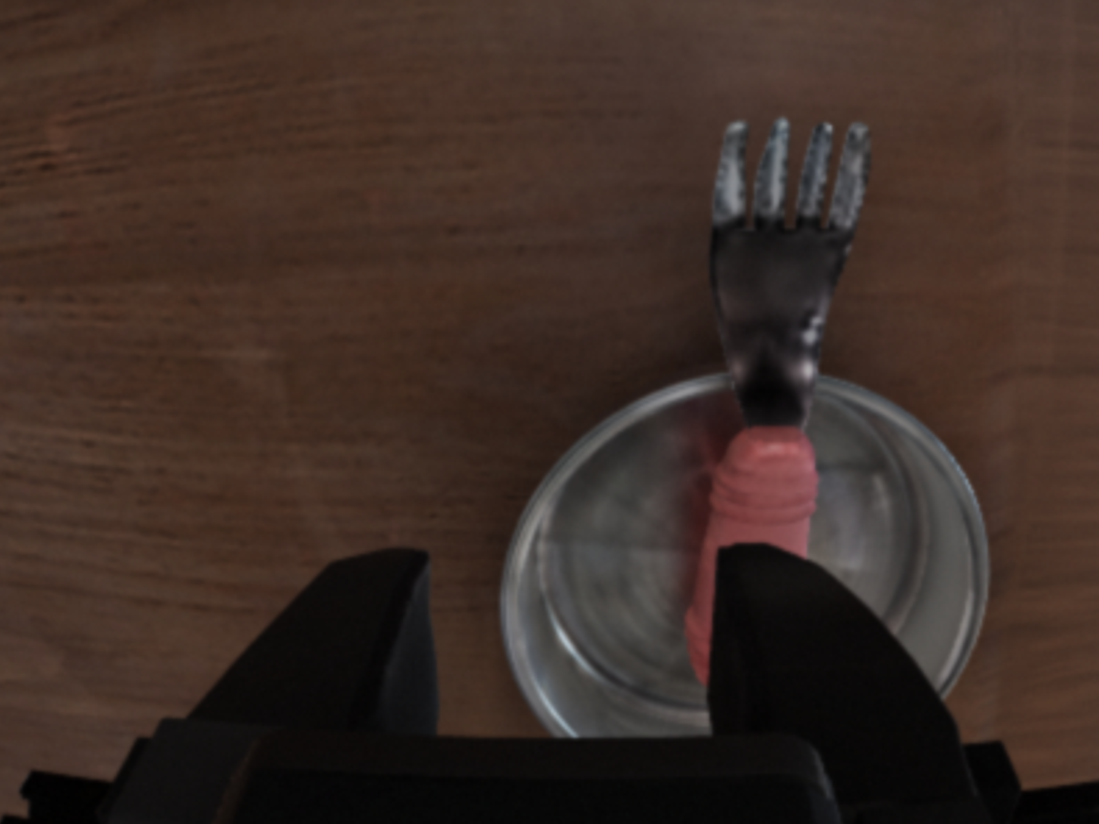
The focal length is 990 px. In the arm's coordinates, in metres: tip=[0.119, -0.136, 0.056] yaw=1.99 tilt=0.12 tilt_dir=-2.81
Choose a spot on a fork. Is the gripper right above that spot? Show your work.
Fork: at (774, 391)
Where the gripper would land: (580, 391)
Offset right in the picture ≈ 0.035 m
Offset up in the picture ≈ 0.009 m
Picture right, in the arm's axes = (cos(yaw), sin(yaw)) = (cos(1.99), sin(1.99)) = (-0.407, 0.913)
Picture up, in the arm's axes = (-sin(yaw), cos(yaw)) = (-0.913, -0.407)
Move = offset right × picture right + offset up × picture up = 0.035 × (-0.407, 0.913) + 0.009 × (-0.913, -0.407) = (-0.022, 0.028) m
Goal = tip + move = (0.119, -0.136) + (-0.022, 0.028) = (0.097, -0.108) m
Length of the move = √((-0.022)² + 0.028²) = 0.036 m
Lined up (within 0.02 m)? 0.036 ≥ 0.02, so no
